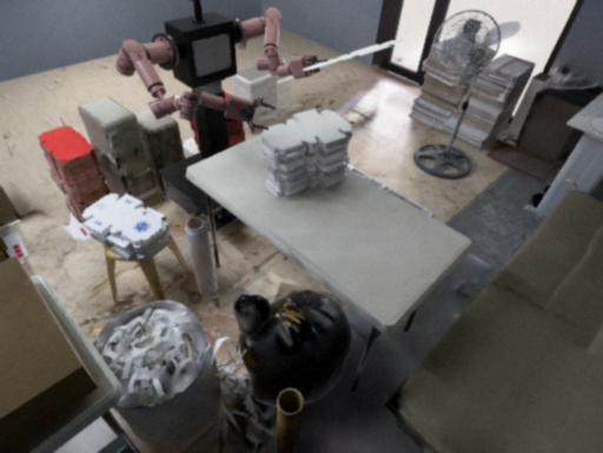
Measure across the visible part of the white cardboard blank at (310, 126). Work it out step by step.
Actual size ≈ 39.1 cm
Edge pixels: (261, 132), (347, 122)
Apparent size = √((347 - 261)² + (132 - 122)²) = 87 px
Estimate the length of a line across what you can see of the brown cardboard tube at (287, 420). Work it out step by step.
Actual size ≈ 8.7 cm
Edge pixels: (277, 420), (301, 421)
Apparent size = √((301 - 277)² + (421 - 420)²) = 24 px
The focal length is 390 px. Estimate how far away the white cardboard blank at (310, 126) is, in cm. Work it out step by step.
Distance from the camera = focal length · actual size / apparent size = 390 · 39.1 / 87 = 175.3 cm
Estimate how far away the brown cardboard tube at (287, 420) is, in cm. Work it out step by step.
Distance from the camera = focal length · actual size / apparent size = 390 · 8.7 / 24 = 141.4 cm
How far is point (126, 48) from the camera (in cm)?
166.5
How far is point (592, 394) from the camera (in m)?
1.497
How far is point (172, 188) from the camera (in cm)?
273.2
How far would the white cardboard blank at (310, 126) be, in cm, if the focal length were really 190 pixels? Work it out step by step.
Distance from the camera = focal length · actual size / apparent size = 190 · 39.1 / 87 = 85.4 cm
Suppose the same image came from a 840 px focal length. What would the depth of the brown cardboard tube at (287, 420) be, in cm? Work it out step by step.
Distance from the camera = focal length · actual size / apparent size = 840 · 8.7 / 24 = 304.5 cm
